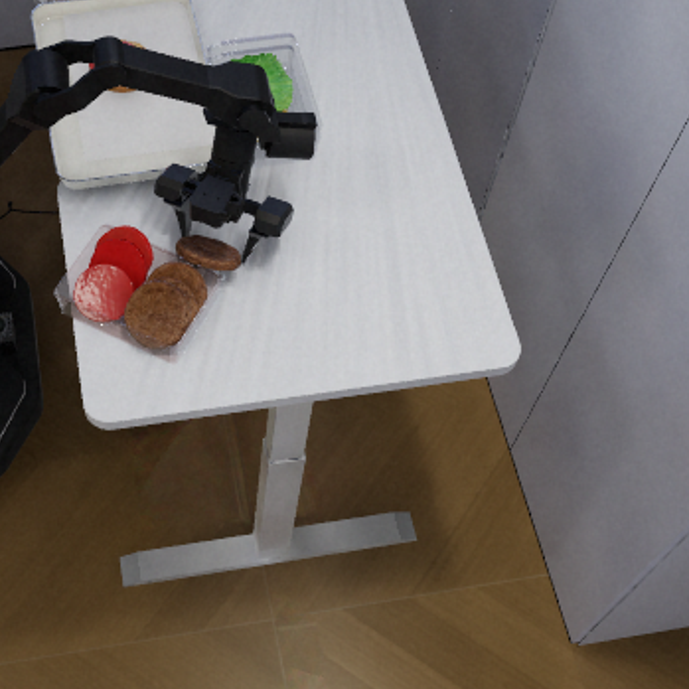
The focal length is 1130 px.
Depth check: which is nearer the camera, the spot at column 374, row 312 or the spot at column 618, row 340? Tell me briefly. It's the spot at column 374, row 312.
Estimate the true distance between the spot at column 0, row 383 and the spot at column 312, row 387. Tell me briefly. I get 98 cm.
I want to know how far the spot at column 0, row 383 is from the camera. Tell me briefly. 225 cm from the camera.
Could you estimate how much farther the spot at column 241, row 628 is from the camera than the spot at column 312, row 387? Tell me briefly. Just about 65 cm.
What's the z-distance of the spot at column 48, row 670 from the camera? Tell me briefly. The spot at column 48, row 670 sits about 208 cm away.
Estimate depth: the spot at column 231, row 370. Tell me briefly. Looks like 152 cm.
